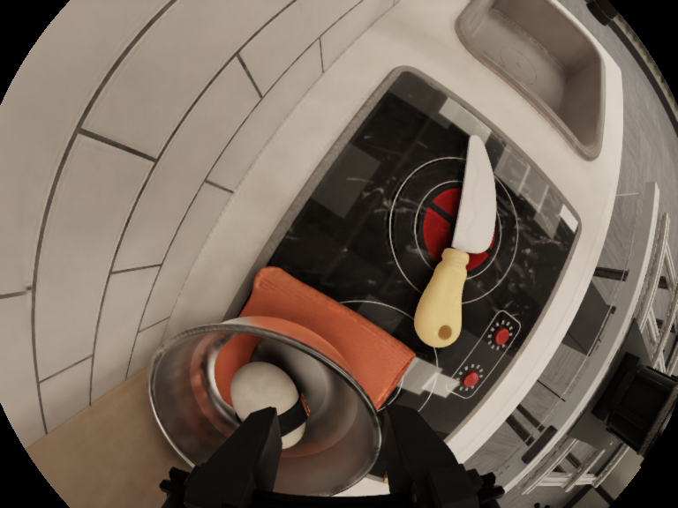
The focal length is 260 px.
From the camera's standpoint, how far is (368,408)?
0.090m

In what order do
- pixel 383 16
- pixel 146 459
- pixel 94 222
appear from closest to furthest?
pixel 94 222 → pixel 146 459 → pixel 383 16

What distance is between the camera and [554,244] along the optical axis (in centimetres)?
14.2

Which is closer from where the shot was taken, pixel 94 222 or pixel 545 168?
pixel 94 222

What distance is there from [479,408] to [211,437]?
192mm

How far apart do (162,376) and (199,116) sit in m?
0.124

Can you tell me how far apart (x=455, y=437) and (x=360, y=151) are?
22.7 centimetres

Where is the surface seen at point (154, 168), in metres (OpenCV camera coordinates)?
(-0.066, -0.031, 0.071)

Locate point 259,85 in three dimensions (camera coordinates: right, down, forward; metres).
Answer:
(-0.036, -0.078, 0.096)

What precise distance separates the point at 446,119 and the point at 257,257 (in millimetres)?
146

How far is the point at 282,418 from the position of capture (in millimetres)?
113

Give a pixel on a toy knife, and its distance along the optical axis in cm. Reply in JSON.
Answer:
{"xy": [474, 238], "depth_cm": 13.5}

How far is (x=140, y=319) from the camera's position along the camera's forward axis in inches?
4.39

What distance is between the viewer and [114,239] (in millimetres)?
69

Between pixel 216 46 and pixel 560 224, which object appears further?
pixel 560 224

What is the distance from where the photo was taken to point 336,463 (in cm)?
11.2

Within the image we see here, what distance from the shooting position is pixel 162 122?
0.062 metres

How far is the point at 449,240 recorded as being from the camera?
0.142 meters
